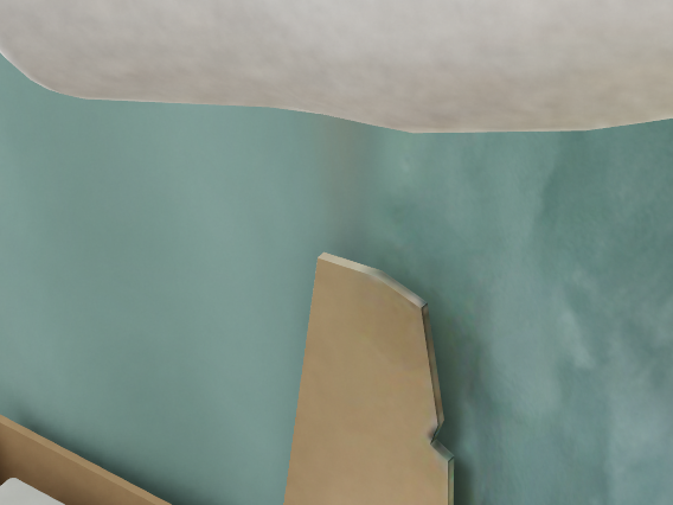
Prompt: How far does the camera sit from the spot at pixel (450, 421)?
1. 0.635 meters
2. 1.201 meters
Response: 2

Prompt: How far does the camera sit from the spot at pixel (565, 69)?
1. 0.602 meters
2. 0.295 meters
Response: 1

Prompt: How far does the camera sit from the spot at pixel (649, 281)?
1. 0.187 meters
2. 1.044 meters
3. 0.588 meters
4. 0.331 meters
Response: 2

Prompt: How far does the camera sit from the spot at pixel (497, 356)?
1. 1.150 meters
2. 1.740 meters
3. 2.633 meters
Response: 1

Prompt: How far does the camera sit from the spot at pixel (307, 443)?
1. 0.305 meters
2. 0.152 meters
3. 0.613 meters
4. 1.232 meters
Response: 4

Prompt: How far does the camera sit from the spot at pixel (66, 211)?
1. 2.389 meters
2. 1.301 meters
3. 0.709 meters
Response: 2

